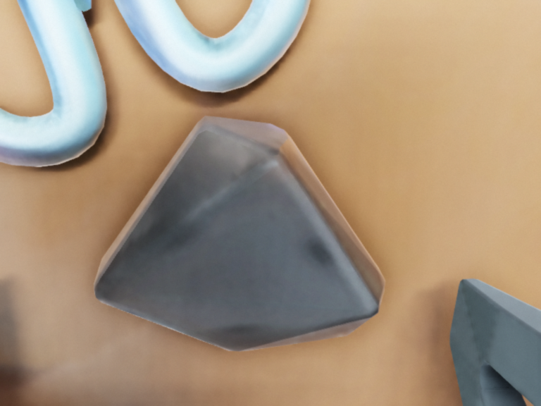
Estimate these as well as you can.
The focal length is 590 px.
What is the depth value of the light blue scissors @ (21, 144)?
The range from the camera to the light blue scissors @ (21, 144) is 98 mm.

At what distance from the camera does the dark angular block @ (229, 211) appear?
From the lens, the dark angular block @ (229, 211) is about 93 mm away.

Quick check: how far is the dark angular block @ (229, 211) from the point at (507, 338)?
A string stretched from the dark angular block @ (229, 211) to the point at (507, 338) would measure 44 mm.

